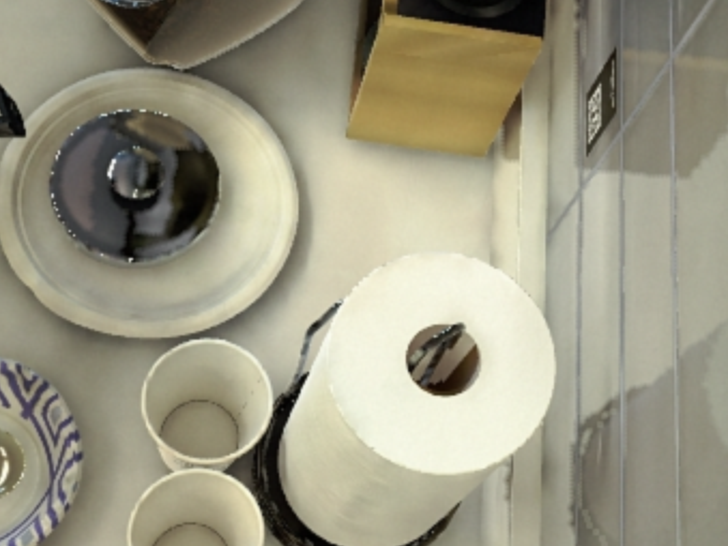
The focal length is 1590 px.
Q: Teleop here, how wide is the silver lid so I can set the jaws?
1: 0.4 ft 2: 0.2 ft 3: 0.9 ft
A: 1
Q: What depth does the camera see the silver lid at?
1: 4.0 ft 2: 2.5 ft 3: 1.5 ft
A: 1
